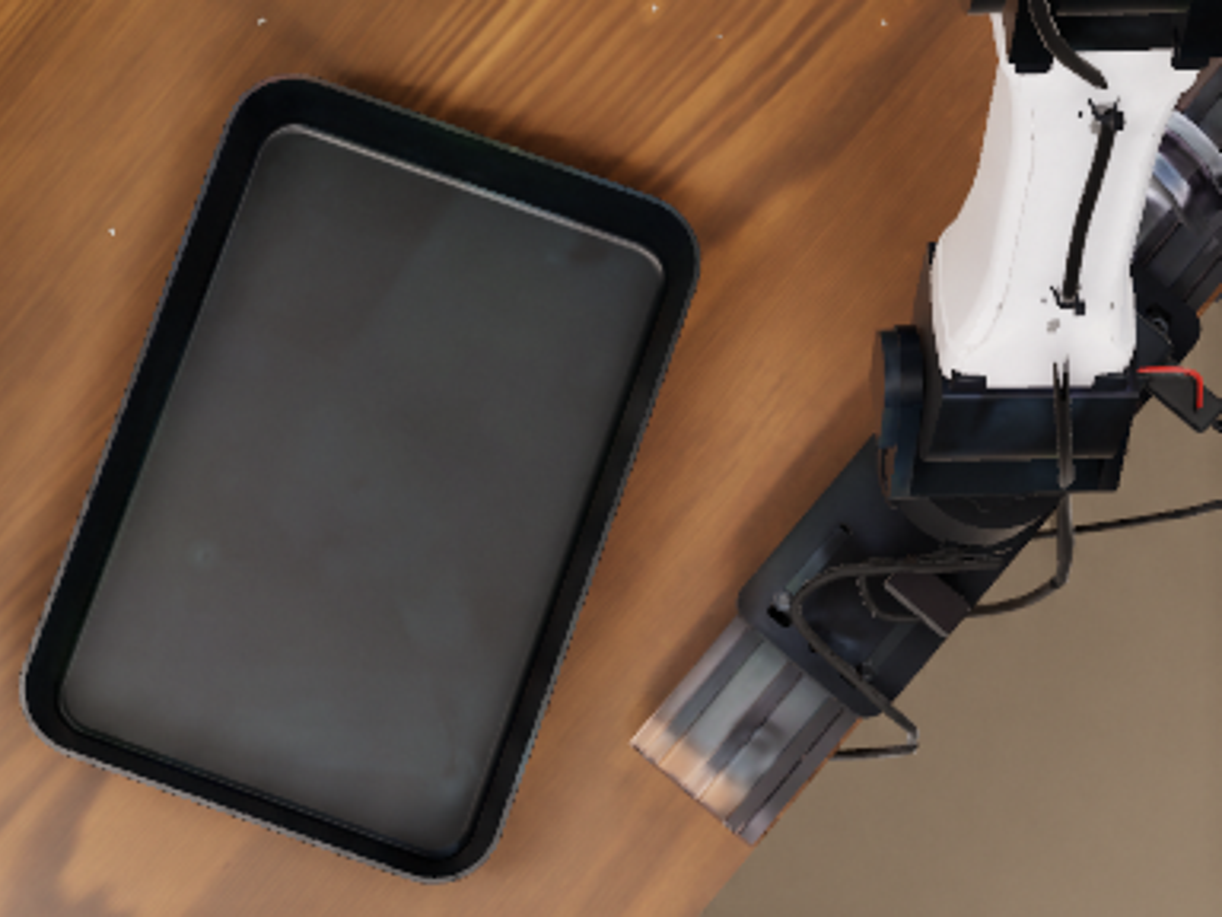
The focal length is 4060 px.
**If you measured the black tray @ (466,355) with a tape, what would you get along its longest side?**
Roughly 0.9 feet.

**Judging by the image, how wide do you think the black tray @ (466,355) is?**
Roughly 0.6 feet.

